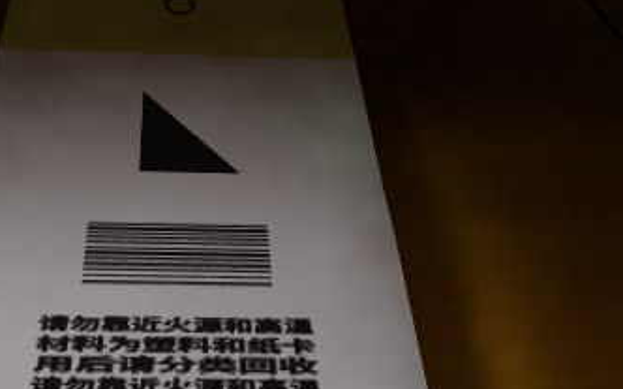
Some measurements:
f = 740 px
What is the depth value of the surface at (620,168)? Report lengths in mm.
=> Approximately 211mm.
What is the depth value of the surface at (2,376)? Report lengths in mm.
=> Approximately 103mm.
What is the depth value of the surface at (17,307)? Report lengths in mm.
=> Approximately 110mm.
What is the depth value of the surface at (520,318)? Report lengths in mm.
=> Approximately 173mm.
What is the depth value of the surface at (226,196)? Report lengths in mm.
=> Approximately 130mm.
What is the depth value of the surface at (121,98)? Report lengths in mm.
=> Approximately 139mm.
